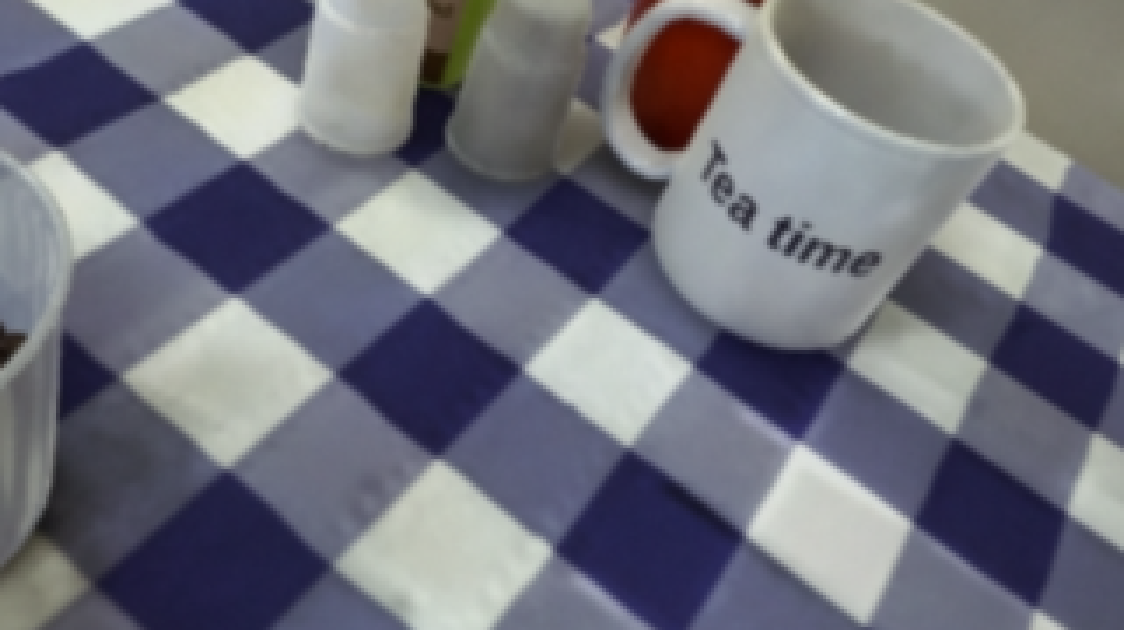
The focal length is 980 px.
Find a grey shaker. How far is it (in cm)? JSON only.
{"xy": [495, 96], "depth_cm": 33.9}
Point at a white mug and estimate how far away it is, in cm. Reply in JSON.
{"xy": [779, 166], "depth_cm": 29.0}
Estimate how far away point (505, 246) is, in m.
0.342
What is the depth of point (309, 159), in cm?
35.0
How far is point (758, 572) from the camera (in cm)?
27.9
